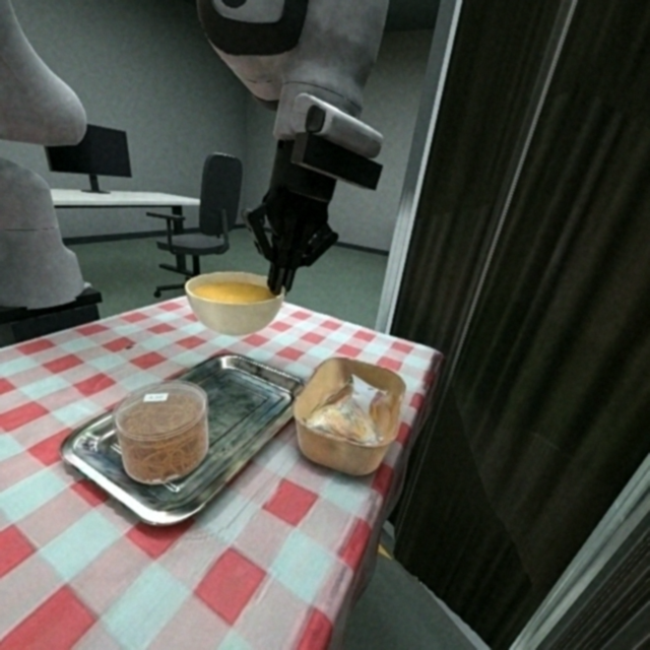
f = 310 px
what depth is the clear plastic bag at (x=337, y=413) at 34.4cm
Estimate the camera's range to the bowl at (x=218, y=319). 34.1cm
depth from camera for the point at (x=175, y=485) 30.5cm
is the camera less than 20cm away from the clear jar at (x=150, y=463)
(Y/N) N
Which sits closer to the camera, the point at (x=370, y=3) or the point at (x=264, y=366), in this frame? The point at (x=370, y=3)
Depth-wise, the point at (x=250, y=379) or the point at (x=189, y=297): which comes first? The point at (x=189, y=297)
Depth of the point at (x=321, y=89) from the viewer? 29.8cm
